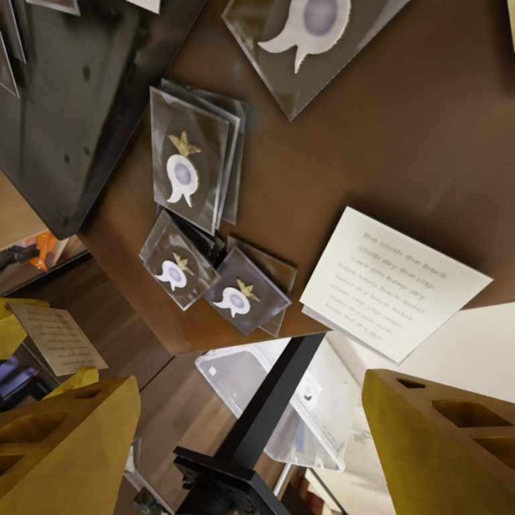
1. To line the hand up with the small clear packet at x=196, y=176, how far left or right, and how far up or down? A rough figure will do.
left: 1 in, then up: 2 in
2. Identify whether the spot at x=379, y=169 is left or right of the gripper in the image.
right
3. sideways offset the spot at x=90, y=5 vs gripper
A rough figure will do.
left: 2 in
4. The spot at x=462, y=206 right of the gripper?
yes
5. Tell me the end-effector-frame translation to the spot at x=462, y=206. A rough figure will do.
right: 3 in, then up: 2 in, then forward: 1 in
